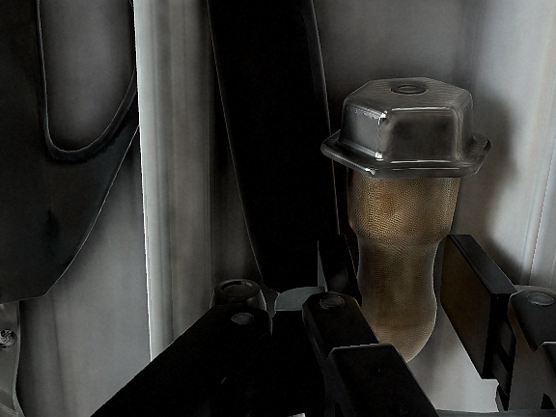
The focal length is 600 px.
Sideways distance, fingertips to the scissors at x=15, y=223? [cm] Maybe 10.8 cm left.
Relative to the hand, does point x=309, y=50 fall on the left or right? I'd say left.
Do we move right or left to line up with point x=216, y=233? Easy: left.
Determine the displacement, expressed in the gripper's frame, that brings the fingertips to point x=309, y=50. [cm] It's 2.5 cm left, 5.8 cm up and 0.7 cm forward.
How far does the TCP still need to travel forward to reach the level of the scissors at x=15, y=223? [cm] Something like 0.6 cm.
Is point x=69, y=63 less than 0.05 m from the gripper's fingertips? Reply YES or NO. NO.
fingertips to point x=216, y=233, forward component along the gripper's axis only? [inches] About 0.8 in.
